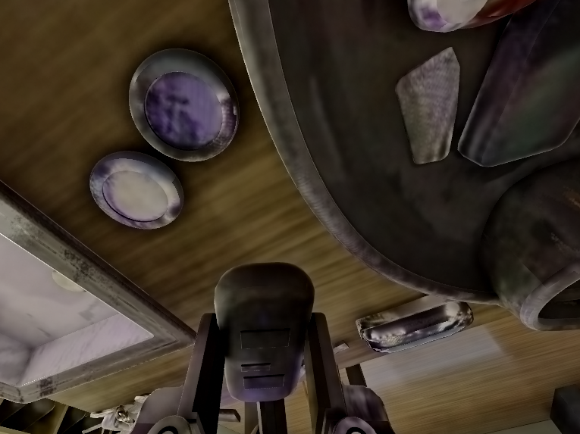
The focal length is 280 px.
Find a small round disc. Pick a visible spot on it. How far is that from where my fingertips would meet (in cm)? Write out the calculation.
Where the fingertips would meet: at (264, 328), depth: about 11.4 cm
Small round disc: at (199, 98), depth: about 9.2 cm
Ahead = object depth - fingertip depth = 9.2 - 11.4 = -2.2 cm
Right of the fingertips: about -2.1 cm
Down from the fingertips: about -8.4 cm
Straight-line distance = sqrt(ahead^2 + right^2 + down^2) = sqrt((-2.2)^2 + (-2.1)^2 + (-8.4)^2) = 8.9 cm
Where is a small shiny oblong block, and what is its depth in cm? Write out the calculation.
Pixel: (393, 331)
Opposite edges: (364, 340), (469, 305)
Size in the image = sqrt((469 - 364)^2 + (340 - 305)^2) = 111 px
Actual size: about 6.8 cm
Distance from the camera = focal length * actual size / size in the image = 280 * 6.8 / 111 = 17.2 cm
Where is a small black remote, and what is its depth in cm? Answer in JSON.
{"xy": [245, 304], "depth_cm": 8.9}
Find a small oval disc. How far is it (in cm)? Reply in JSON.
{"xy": [154, 201], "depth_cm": 11.5}
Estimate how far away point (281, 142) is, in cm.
6.2
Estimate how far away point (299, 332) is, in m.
0.102
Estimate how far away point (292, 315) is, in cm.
9.5
